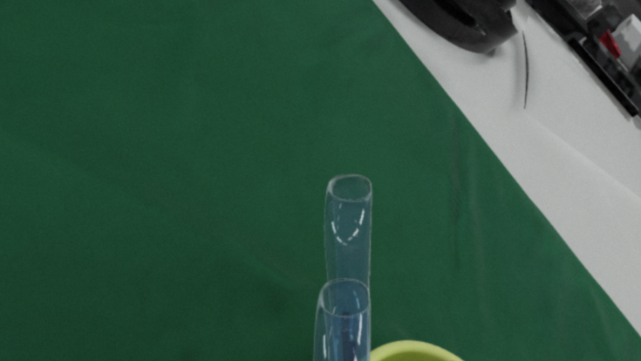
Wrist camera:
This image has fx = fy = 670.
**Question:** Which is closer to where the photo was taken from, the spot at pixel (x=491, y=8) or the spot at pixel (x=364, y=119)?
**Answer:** The spot at pixel (x=364, y=119).

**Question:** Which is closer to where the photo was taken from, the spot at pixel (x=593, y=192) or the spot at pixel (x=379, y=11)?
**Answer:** The spot at pixel (x=379, y=11).

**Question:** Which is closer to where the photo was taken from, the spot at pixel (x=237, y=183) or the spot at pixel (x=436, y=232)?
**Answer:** The spot at pixel (x=237, y=183).

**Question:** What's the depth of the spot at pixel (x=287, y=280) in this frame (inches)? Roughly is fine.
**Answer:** 12 in.

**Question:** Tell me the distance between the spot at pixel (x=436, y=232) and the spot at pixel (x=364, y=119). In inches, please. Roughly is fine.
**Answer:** 3 in.

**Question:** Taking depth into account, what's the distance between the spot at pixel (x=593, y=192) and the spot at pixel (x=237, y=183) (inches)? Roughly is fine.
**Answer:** 19 in.

